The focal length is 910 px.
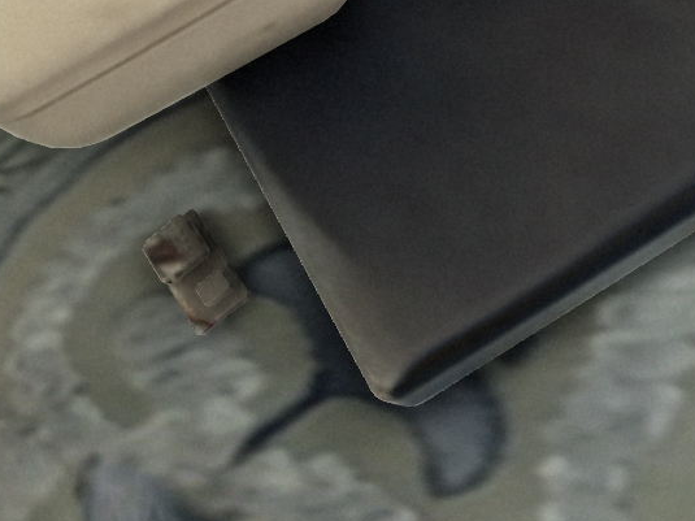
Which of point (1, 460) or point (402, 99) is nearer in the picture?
point (402, 99)

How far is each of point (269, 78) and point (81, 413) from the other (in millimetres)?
60

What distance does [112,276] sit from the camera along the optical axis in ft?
0.490

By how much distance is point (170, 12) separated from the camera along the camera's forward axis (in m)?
0.108

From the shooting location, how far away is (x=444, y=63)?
12.2 centimetres

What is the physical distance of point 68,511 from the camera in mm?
140

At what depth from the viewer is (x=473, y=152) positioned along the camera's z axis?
0.385 ft

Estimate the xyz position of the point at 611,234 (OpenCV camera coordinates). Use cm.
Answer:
(3.2, -0.3, 10.9)

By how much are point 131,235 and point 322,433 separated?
4.6 centimetres

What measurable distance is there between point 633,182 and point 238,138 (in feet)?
0.182

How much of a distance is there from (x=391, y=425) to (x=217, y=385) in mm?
28

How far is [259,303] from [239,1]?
49 millimetres

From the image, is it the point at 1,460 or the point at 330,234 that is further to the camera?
the point at 1,460

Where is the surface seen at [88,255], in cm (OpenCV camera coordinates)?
(-4.3, -0.1, 15.1)

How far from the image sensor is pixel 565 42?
117mm

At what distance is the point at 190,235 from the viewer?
0.140 meters

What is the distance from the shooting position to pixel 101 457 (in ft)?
0.466

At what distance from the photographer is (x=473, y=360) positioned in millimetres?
117

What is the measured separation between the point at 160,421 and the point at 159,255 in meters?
0.025

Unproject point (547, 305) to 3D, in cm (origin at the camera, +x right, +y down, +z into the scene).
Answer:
(2.5, 0.6, 11.2)
